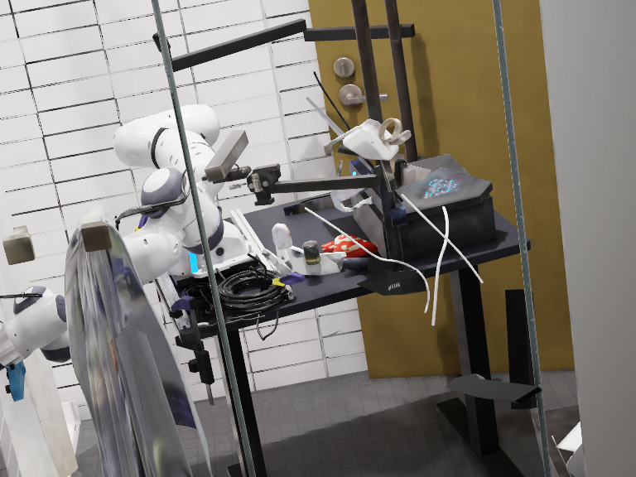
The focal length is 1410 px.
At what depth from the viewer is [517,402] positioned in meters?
2.77

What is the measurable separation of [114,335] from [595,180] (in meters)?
0.95

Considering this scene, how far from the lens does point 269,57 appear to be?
4.09 metres

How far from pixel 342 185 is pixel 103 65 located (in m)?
1.39

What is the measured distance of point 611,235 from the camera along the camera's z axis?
2652 mm

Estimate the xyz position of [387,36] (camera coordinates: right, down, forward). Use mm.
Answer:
(186, -541, 3795)

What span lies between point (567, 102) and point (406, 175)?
26.00 inches

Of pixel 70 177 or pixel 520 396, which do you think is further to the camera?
pixel 70 177

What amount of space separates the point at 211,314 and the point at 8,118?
46.49 inches

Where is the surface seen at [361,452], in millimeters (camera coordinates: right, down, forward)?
(125, 617, 4077)

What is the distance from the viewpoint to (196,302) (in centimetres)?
323.3

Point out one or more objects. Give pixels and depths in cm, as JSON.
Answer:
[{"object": "dark pouch", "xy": [357, 264], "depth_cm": 330.0}, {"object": "white plastic gadget", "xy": [366, 137], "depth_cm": 300.6}]

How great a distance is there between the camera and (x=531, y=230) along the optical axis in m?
4.15

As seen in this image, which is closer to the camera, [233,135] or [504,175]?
[233,135]

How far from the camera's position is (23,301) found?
119.80 inches

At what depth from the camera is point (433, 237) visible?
10.905ft

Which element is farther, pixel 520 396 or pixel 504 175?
pixel 504 175

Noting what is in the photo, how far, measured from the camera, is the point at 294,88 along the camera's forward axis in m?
4.15
